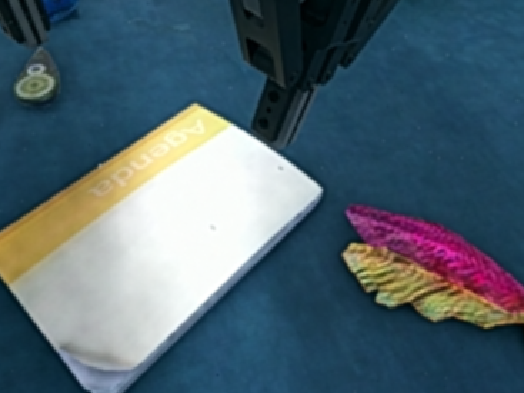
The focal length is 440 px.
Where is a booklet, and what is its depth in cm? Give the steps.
Position in the image: (123, 252)
Edges: (40, 329), (245, 132)
Apparent span = √((245 - 40)² + (329 - 132)²) = 284 px
True span ≈ 20.9 cm
Depth = focal length × true span / apparent span = 440 × 20.9 / 284 = 32.4 cm
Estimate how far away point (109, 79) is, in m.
0.431
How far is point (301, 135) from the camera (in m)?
0.382
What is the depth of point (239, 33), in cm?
17.9
